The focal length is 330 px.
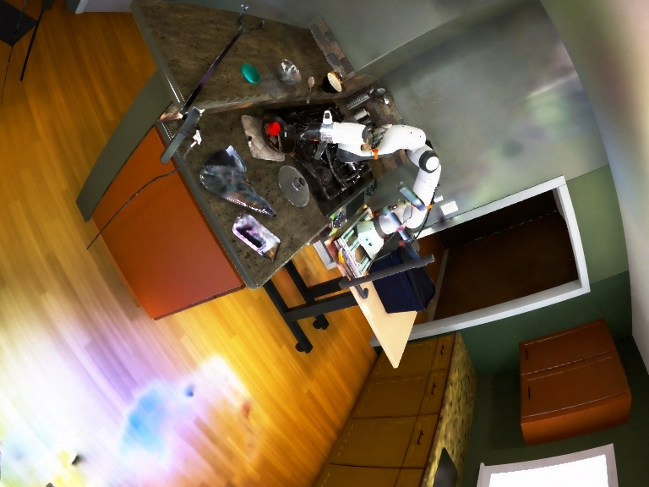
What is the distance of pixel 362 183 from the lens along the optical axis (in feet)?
6.431

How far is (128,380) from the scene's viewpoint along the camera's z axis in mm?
1341

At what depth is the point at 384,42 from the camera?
1.556 meters

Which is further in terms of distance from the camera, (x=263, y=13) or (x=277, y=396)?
(x=277, y=396)

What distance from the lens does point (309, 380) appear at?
2.356m

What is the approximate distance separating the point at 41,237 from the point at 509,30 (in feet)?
9.612

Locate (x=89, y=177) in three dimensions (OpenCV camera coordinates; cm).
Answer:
(-107.0, -29.8, 122.2)

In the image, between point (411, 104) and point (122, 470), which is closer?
point (122, 470)

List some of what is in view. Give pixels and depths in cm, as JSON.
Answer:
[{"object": "shiny crumpled bag", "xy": [228, 187], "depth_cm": 104.1}, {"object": "frying pan", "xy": [288, 147], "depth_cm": 139.9}, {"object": "steel mixing bowl", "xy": [287, 77], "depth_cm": 118.0}, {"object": "glass pan lid", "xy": [293, 177], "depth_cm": 135.2}, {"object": "stovetop grate", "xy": [344, 188], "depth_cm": 163.7}]

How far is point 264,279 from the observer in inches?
42.54

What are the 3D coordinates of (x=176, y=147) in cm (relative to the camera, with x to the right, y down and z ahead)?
(-38.3, -24.8, 77.2)

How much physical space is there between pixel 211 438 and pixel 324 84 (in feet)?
6.520

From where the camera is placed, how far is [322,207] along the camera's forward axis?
150.5 centimetres

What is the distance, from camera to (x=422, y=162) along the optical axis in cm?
142.1

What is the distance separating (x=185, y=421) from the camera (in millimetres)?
1497

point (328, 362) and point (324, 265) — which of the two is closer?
point (328, 362)

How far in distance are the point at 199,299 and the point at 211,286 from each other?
125 millimetres

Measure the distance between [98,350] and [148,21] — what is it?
140.8 centimetres
